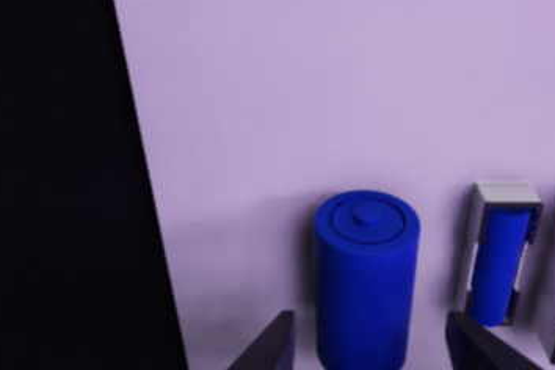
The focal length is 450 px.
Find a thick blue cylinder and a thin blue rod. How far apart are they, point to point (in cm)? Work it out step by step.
Thick blue cylinder: at (373, 333), depth ≈ 13.9 cm
Thin blue rod: at (491, 282), depth ≈ 15.4 cm
Gap in the image plane ≈ 4.3 cm
Depth gap = 15.4 − 13.9 = 1.5 cm
Straight-line distance = √(gap in the image plane² + depth gap²) = √(4.3² + 1.5²) = 4.6 cm
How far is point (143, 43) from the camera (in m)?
0.132
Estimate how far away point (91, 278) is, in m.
0.183
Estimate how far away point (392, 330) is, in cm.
14.2
